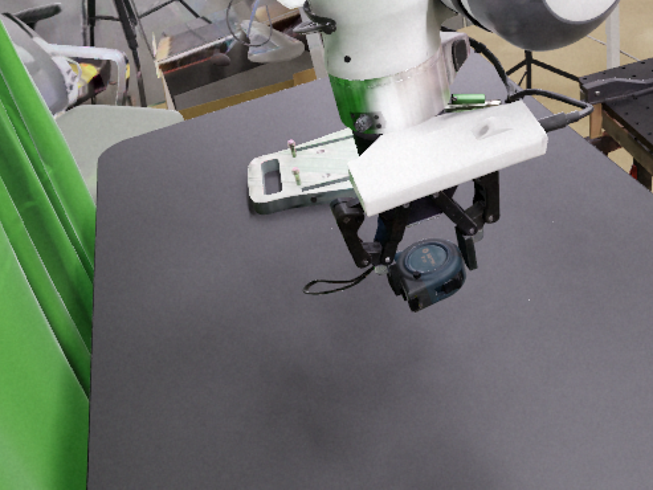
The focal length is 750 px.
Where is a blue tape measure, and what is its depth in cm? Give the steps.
Location: (423, 277)
Edges: (401, 283), (462, 256)
Apparent span = √((462 − 401)² + (283 − 256)²) = 67 px
Actual span ≈ 5.8 cm
Depth = focal length × actual span / apparent span = 750 × 5.8 / 67 = 64.9 cm
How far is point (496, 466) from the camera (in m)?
0.64
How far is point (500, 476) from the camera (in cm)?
63.2
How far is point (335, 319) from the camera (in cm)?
83.6
